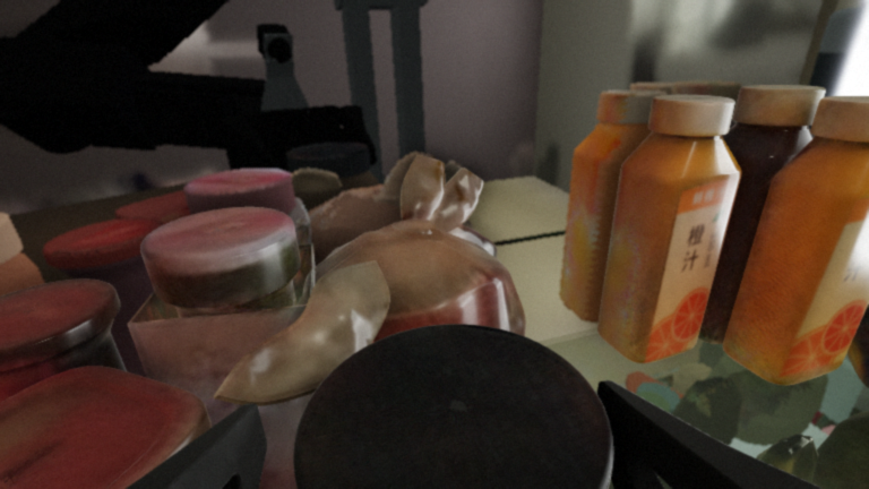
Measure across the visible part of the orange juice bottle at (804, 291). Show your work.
True size ~ 14.0 cm
Opposite edges: (777, 384), (850, 141)
Size in the image = sqrt((850 - 777)**2 + (384 - 141)**2) = 254 px
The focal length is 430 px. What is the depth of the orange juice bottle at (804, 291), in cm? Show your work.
Depth = focal length * true size / size in the image = 430 * 14.0 / 254 = 23.7 cm
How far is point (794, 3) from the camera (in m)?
0.26
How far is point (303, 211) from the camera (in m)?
0.22
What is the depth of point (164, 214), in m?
0.20
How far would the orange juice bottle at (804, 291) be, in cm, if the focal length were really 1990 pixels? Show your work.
Depth = focal length * true size / size in the image = 1990 * 14.0 / 254 = 109.7 cm
